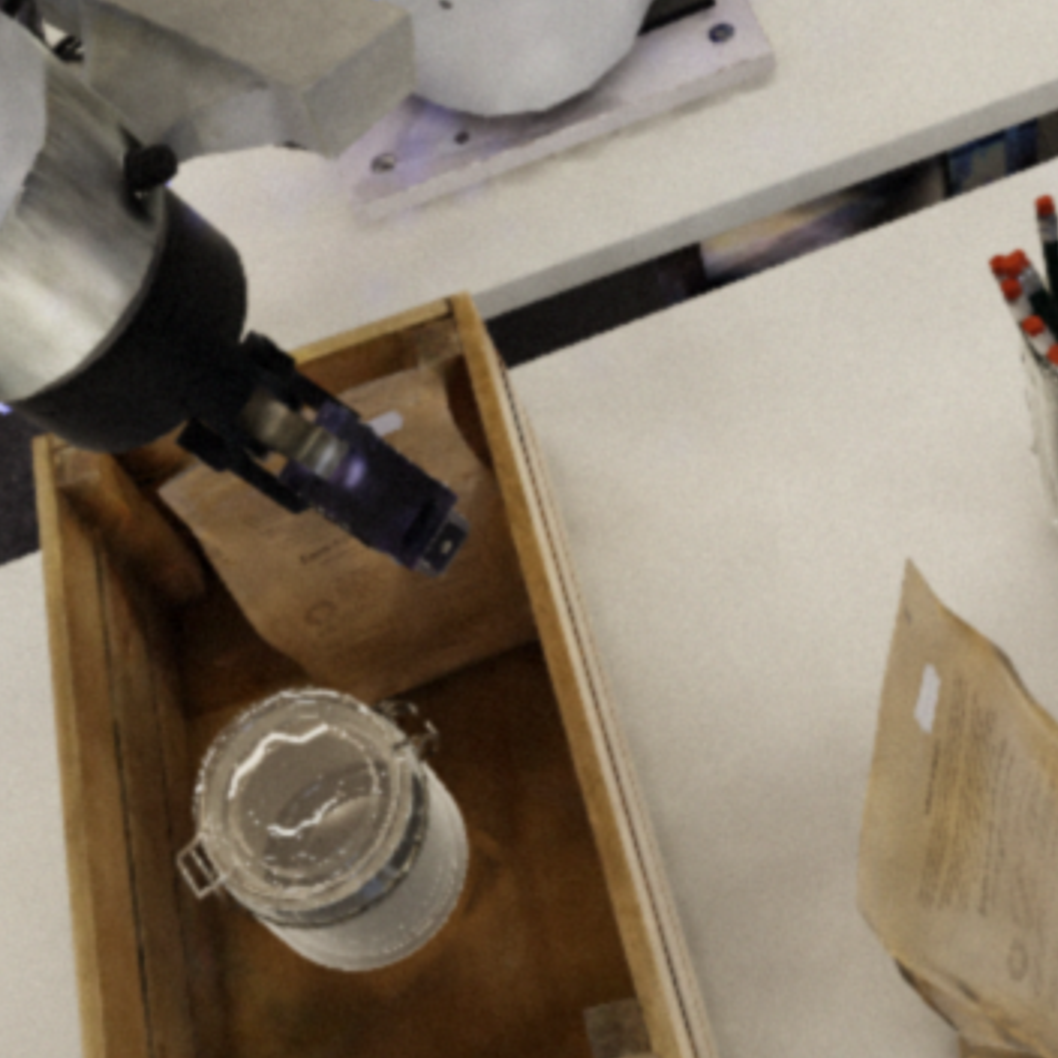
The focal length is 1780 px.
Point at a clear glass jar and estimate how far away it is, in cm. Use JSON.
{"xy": [353, 849], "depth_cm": 71.7}
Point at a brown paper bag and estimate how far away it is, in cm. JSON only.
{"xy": [942, 897], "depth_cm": 60.5}
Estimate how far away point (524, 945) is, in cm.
77.9
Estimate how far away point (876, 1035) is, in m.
0.721
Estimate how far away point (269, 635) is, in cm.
81.1
